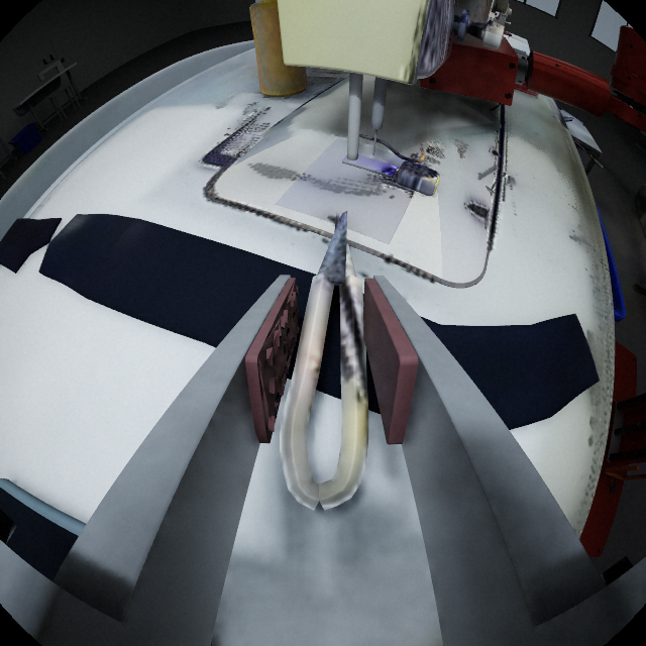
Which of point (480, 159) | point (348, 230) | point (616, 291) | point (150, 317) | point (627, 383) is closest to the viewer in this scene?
point (150, 317)

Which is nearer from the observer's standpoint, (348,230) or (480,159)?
(348,230)

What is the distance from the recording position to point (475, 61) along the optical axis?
0.130 metres

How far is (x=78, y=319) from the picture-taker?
5.16 inches

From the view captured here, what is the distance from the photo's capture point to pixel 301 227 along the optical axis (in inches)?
5.86

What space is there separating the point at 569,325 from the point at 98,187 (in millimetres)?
353

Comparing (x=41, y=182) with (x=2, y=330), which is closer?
(x=2, y=330)

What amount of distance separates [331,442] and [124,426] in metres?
0.094

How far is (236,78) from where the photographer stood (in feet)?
0.868

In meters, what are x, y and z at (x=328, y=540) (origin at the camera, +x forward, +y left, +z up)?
(0.090, -0.002, -0.081)

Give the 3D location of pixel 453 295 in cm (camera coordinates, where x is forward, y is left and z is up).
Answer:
(13.1, -6.2, 1.3)

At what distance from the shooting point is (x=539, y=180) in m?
0.173

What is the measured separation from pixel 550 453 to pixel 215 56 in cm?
87.5

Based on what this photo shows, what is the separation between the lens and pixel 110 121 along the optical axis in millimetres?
407

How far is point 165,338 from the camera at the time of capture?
125mm

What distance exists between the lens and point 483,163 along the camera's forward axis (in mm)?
176

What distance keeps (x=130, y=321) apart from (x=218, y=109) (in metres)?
0.227
